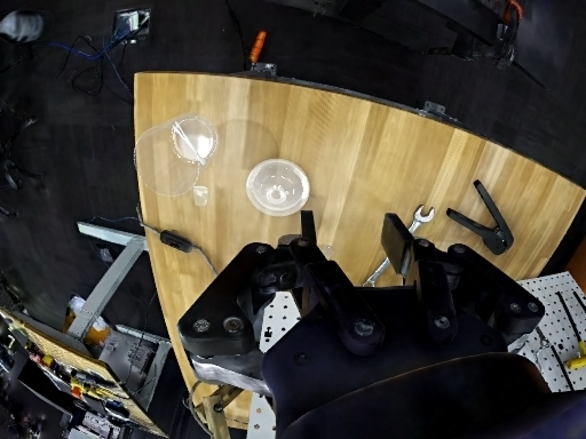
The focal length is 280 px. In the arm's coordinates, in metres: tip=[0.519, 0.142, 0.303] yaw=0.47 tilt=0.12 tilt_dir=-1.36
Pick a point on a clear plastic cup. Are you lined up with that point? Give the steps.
Clear plastic cup: pixel (173, 167)
Spot straight below the gripper: (325, 132)
Error right in the image ≈ -0.212 m
Error up in the image ≈ -0.040 m
Image right, in the arm's axes = (cos(yaw), sin(yaw)) = (cos(0.47), sin(0.47)) = (0.892, 0.453)
Image up, in the arm's axes = (-sin(yaw), cos(yaw)) = (-0.453, 0.892)
Move = error right × image right + error up × image up = -0.212 × (0.892, 0.453) + (-0.040) × (-0.453, 0.892) = (-0.171, -0.132) m
New position = tip + move = (0.519, 0.142) + (-0.171, -0.132) = (0.348, 0.010) m
Length of the move = √((-0.171)² + (-0.132)²) = 0.216 m
Lined up (within 0.02 m)? 0.216 ≥ 0.02, so no
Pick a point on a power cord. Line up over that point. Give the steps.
Power cord: pixel (181, 242)
Spot straight below the gripper: (325, 132)
Error right in the image ≈ -0.237 m
Error up in the image ≈ -0.189 m
Image right, in the arm's axes = (cos(yaw), sin(yaw)) = (cos(0.47), sin(0.47)) = (0.892, 0.453)
Image up, in the arm's axes = (-sin(yaw), cos(yaw)) = (-0.453, 0.892)
Move = error right × image right + error up × image up = -0.237 × (0.892, 0.453) + (-0.189) × (-0.453, 0.892) = (-0.126, -0.276) m
New position = tip + move = (0.519, 0.142) + (-0.126, -0.276) = (0.393, -0.134) m
Length of the move = √((-0.126)² + (-0.276)²) = 0.303 m
Lined up before moving (within 0.02 m)? 0.303 ≥ 0.02, so no
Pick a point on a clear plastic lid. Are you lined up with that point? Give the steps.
Clear plastic lid: pixel (267, 190)
Spot straight below the gripper: (325, 132)
Error right in the image ≈ -0.078 m
Error up in the image ≈ -0.079 m
Image right, in the arm's axes = (cos(yaw), sin(yaw)) = (cos(0.47), sin(0.47)) = (0.892, 0.453)
Image up, in the arm's axes = (-sin(yaw), cos(yaw)) = (-0.453, 0.892)
Move = error right × image right + error up × image up = -0.078 × (0.892, 0.453) + (-0.079) × (-0.453, 0.892) = (-0.034, -0.106) m
New position = tip + move = (0.519, 0.142) + (-0.034, -0.106) = (0.485, 0.036) m
Length of the move = √((-0.034)² + (-0.106)²) = 0.111 m
Lined up (within 0.02 m)? 0.111 ≥ 0.02, so no
